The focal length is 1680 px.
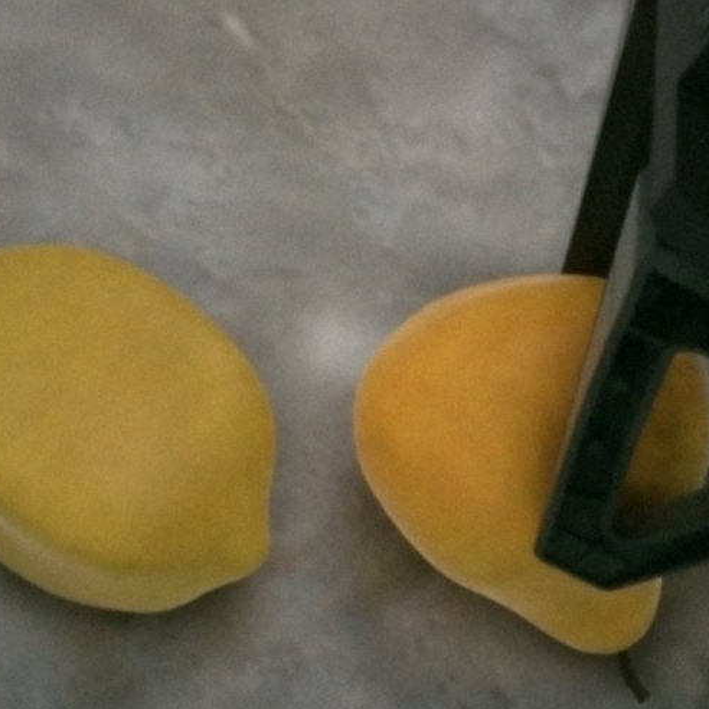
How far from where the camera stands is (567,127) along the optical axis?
33.6cm

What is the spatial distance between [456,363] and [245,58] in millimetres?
111

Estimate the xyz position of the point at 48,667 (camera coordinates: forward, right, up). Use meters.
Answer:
(0.285, -0.051, -0.053)

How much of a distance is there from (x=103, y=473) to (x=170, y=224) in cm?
7.9

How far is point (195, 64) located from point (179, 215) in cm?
3.5

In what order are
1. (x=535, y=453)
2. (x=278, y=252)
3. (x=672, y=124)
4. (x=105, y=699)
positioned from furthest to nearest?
1. (x=278, y=252)
2. (x=105, y=699)
3. (x=535, y=453)
4. (x=672, y=124)

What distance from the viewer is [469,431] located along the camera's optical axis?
253mm

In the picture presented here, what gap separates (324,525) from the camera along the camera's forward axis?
0.298 metres

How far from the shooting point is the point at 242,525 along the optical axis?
0.269 metres

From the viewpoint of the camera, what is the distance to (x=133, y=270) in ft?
0.898

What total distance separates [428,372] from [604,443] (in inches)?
1.38

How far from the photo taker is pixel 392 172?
0.330 m

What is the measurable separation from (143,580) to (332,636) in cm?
4.2

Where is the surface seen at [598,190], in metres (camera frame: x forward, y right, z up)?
(0.276, 0.040, 0.027)

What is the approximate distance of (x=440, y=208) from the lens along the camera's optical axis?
12.88 inches

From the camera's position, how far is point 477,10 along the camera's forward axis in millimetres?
348

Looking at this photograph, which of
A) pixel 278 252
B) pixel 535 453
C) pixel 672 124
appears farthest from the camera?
pixel 278 252

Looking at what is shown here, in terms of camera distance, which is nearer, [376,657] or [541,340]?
[541,340]

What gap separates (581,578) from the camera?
0.257 metres

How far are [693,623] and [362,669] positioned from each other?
0.192 feet

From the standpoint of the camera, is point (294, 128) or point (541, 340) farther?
point (294, 128)

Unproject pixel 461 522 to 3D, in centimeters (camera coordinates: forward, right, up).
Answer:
(25.7, 1.6, -2.6)

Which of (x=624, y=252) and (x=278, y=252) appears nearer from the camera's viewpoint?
(x=624, y=252)
